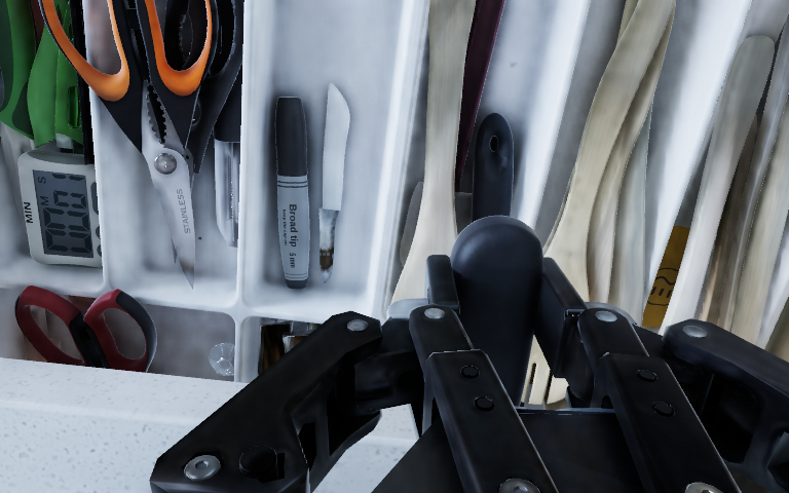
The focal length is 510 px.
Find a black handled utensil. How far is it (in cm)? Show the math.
Location: (486, 191)
Opposite edges: (473, 166), (513, 168)
Size in the image = sqrt((513 - 473)**2 + (168 - 166)**2) = 40 px
Actual size ~ 2.7 cm
Distance = focal length * actual size / size in the image = 510 * 2.7 / 40 = 34.4 cm
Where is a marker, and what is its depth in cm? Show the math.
Location: (290, 201)
Opposite edges: (279, 231), (309, 231)
Size in the image = 309 - 279 = 30 px
Actual size ~ 2.1 cm
Distance = focal length * actual size / size in the image = 510 * 2.1 / 30 = 35.7 cm
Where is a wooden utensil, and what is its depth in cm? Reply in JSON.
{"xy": [565, 244], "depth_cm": 34.2}
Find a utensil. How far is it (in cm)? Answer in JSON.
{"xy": [721, 175], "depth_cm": 33.8}
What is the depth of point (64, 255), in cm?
37.1
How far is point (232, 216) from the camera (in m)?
0.373
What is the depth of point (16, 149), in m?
0.354
